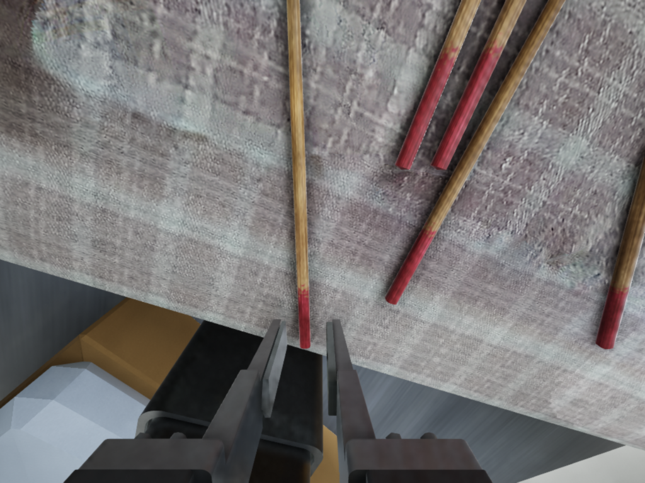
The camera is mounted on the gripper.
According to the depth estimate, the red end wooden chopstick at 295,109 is 9.7 cm from the camera.
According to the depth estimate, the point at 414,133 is 9.9 cm from the camera.
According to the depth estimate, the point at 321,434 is 22.4 cm from the camera.
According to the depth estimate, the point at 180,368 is 22.4 cm from the camera.
